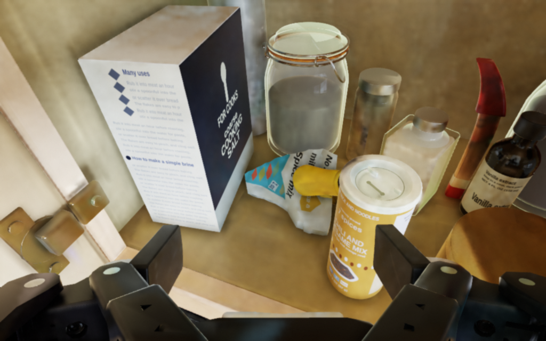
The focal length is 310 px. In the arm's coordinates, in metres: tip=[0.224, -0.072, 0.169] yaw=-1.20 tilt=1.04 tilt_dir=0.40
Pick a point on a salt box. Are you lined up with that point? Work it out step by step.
Salt box: at (157, 104)
Going straight down, the gripper lands at: (281, 327)
Error right in the picture ≈ -0.082 m
Error up in the picture ≈ 0.094 m
Picture right, in the arm's axes = (cos(yaw), sin(yaw)) = (cos(-1.20), sin(-1.20)) = (0.362, -0.932)
Picture up, in the arm's axes = (-sin(yaw), cos(yaw)) = (0.932, 0.362)
Move = error right · picture right + error up · picture up = -0.082 · (0.362, -0.932) + 0.094 · (0.932, 0.362) = (0.058, 0.110) m
Target = tip + move = (0.224, -0.072) + (0.058, 0.110) = (0.282, 0.038) m
Distance to move = √(0.058² + 0.110²) = 0.124 m
Lined up (within 0.02 m)? 0.124 ≥ 0.02, so no
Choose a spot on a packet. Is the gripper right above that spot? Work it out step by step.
Packet: at (318, 183)
Going straight down, the gripper lands at: (281, 327)
Error right in the picture ≈ 0.037 m
Error up in the picture ≈ 0.123 m
Picture right, in the arm's axes = (cos(yaw), sin(yaw)) = (cos(-1.20), sin(-1.20)) = (0.362, -0.932)
Picture up, in the arm's axes = (-sin(yaw), cos(yaw)) = (0.932, 0.362)
Move = error right · picture right + error up · picture up = 0.037 · (0.362, -0.932) + 0.123 · (0.932, 0.362) = (0.128, 0.010) m
Target = tip + move = (0.224, -0.072) + (0.128, 0.010) = (0.352, -0.062) m
Distance to move = √(0.128² + 0.010²) = 0.128 m
Lined up (within 0.02 m)? 0.128 ≥ 0.02, so no
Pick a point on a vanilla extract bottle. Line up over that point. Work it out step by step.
Vanilla extract bottle: at (488, 185)
Going straight down, the gripper lands at: (281, 327)
Error right in the picture ≈ 0.180 m
Error up in the picture ≈ 0.098 m
Picture right, in the arm's axes = (cos(yaw), sin(yaw)) = (cos(-1.20), sin(-1.20)) = (0.362, -0.932)
Picture up, in the arm's axes = (-sin(yaw), cos(yaw)) = (0.932, 0.362)
Move = error right · picture right + error up · picture up = 0.180 · (0.362, -0.932) + 0.098 · (0.932, 0.362) = (0.156, -0.132) m
Target = tip + move = (0.224, -0.072) + (0.156, -0.132) = (0.380, -0.204) m
Distance to move = √(0.156² + (-0.132)²) = 0.204 m
Lined up already (within 0.02 m)? 0.204 ≥ 0.02, so no
